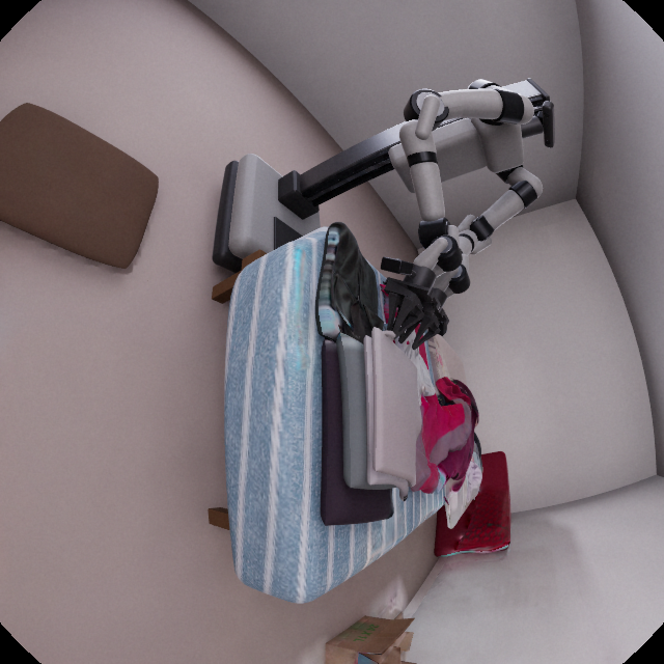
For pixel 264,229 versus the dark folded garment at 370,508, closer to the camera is the dark folded garment at 370,508.
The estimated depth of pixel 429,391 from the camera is 1.000 m.
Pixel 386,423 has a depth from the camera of 0.457 m.
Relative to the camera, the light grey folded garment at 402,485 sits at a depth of 0.501 m.
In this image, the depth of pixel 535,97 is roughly 0.598 m.
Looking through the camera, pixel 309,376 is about 0.529 m away.
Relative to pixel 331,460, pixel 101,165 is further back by 0.125 m.
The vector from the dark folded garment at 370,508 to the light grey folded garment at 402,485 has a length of 0.073 m.
